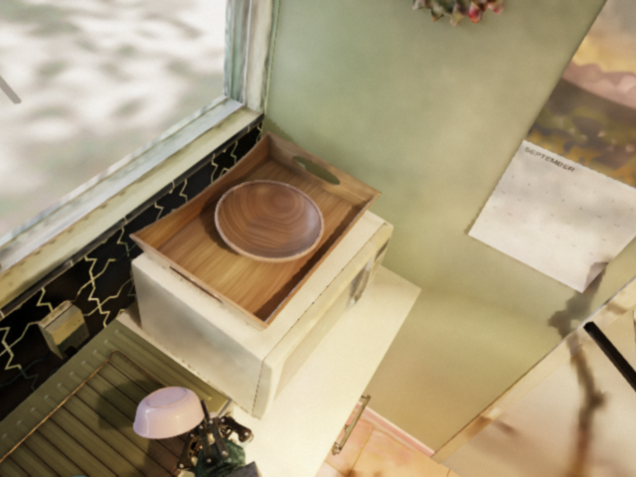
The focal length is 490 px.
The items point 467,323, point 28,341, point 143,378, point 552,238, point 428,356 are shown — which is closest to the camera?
point 143,378

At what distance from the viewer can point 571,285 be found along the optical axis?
3.973 feet

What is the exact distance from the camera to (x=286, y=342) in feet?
3.24

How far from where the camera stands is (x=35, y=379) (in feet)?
3.59

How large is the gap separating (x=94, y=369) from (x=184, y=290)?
227 mm

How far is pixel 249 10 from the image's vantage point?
4.022 feet

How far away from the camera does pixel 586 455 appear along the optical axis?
5.233 ft

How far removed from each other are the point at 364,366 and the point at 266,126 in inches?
29.66

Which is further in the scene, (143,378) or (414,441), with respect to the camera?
(414,441)

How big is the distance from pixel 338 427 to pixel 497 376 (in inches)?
26.16

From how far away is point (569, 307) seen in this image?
1288 millimetres

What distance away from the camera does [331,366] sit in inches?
51.46

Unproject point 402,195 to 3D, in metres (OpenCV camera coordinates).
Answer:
(0.234, -0.120, 1.351)

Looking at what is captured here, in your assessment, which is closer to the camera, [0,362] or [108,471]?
[108,471]

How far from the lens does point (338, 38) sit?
45.88 inches

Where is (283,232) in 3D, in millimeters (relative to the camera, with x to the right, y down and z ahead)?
(-82, -16, 1159)

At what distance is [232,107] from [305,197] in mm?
437
